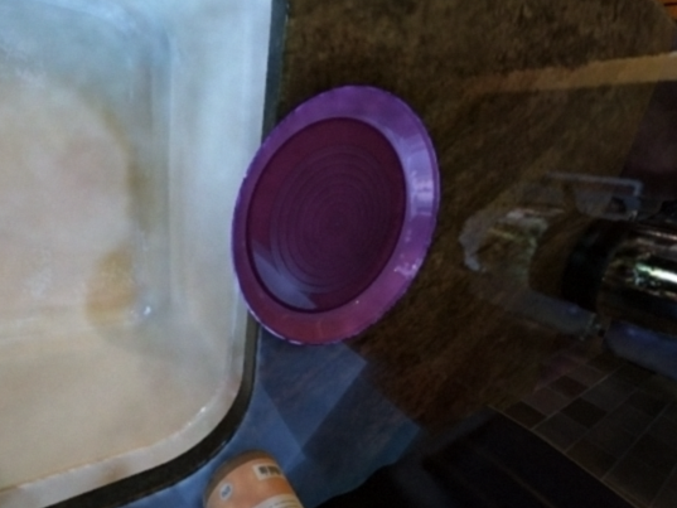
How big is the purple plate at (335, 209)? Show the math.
True span ≈ 18.7 cm
Edges: (285, 340), (385, 90)
Apparent span = √((385 - 285)² + (340 - 90)²) = 269 px
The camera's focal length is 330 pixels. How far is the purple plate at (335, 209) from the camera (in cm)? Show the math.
Distance from the camera = focal length × true span / apparent span = 330 × 18.7 / 269 = 22.9 cm
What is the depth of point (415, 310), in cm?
35.6
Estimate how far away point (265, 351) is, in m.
0.264
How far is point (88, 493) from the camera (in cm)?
24.4
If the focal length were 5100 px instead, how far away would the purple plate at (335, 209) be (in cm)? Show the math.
Distance from the camera = focal length × true span / apparent span = 5100 × 18.7 / 269 = 354.5 cm
